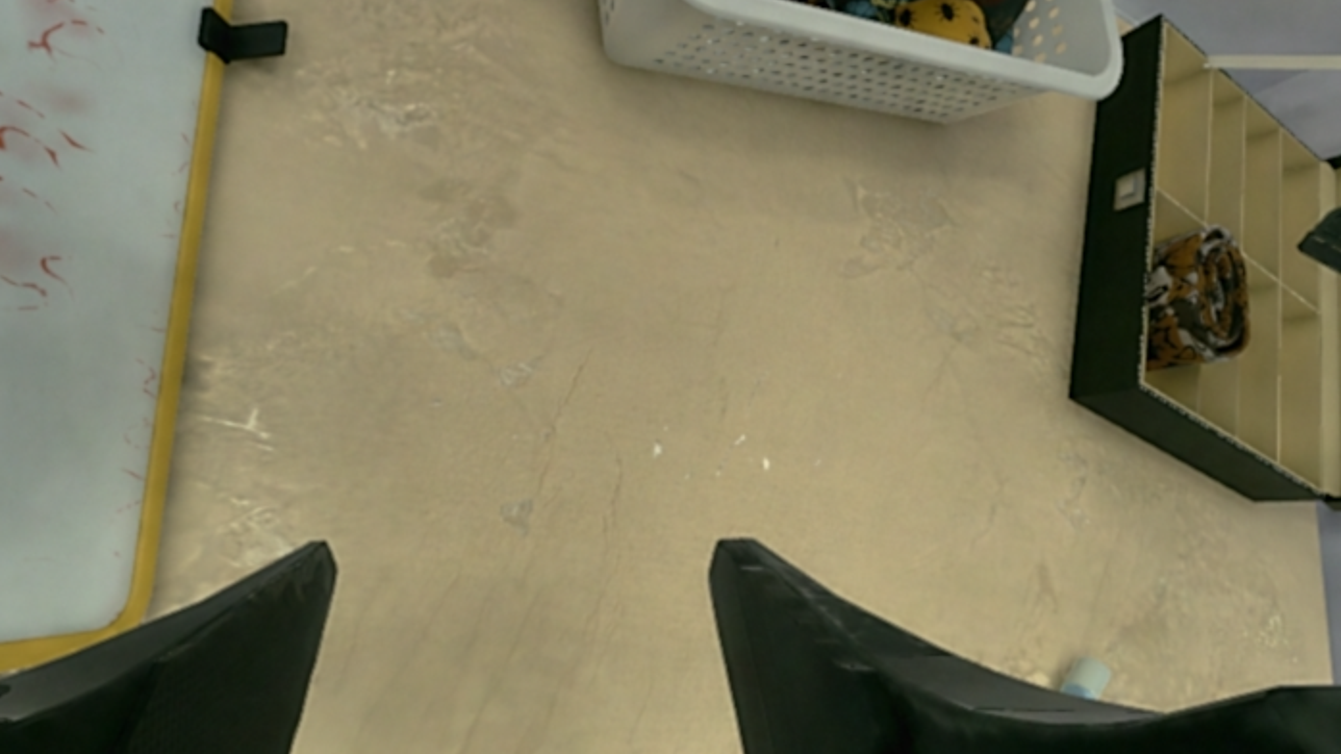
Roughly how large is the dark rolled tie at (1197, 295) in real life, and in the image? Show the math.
Real size ~ 9.5 cm
Opposite edges: (1197, 231), (1197, 365)
Size in the image = 365 - 231 = 134 px
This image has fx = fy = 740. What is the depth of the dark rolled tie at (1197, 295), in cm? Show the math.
Depth = focal length * real size / size in the image = 740 * 9.5 / 134 = 52.5 cm
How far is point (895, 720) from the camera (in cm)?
8.0
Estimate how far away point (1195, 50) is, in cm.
61.9
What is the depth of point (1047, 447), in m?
0.535
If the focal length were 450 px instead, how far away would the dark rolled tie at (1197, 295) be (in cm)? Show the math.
Depth = focal length * real size / size in the image = 450 * 9.5 / 134 = 31.9 cm
